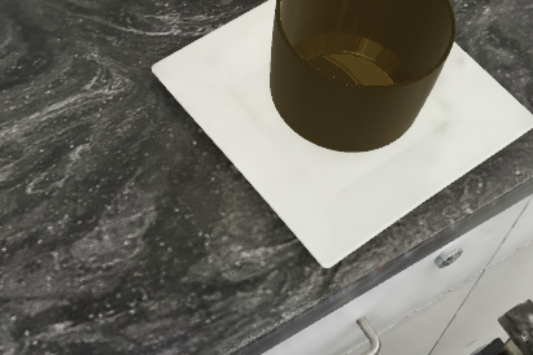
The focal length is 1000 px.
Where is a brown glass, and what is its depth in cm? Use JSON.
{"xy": [375, 44], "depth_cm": 68.3}
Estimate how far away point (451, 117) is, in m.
0.664
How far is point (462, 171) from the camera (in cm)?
62.9
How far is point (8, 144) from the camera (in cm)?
65.1
